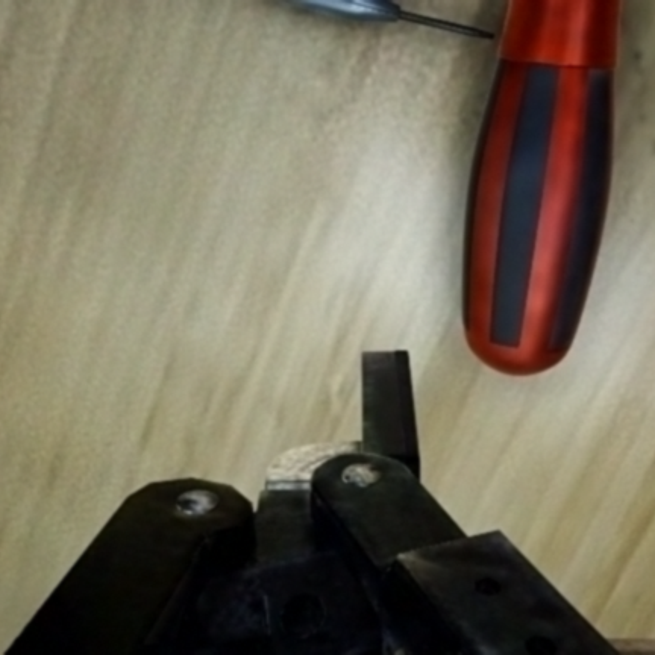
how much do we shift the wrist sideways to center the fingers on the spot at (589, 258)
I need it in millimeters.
15 to the right
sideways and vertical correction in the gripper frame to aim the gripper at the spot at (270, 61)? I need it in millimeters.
57 to the left, then 41 up
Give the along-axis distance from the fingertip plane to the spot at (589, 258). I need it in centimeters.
7.3
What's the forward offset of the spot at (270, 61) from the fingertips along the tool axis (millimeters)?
101
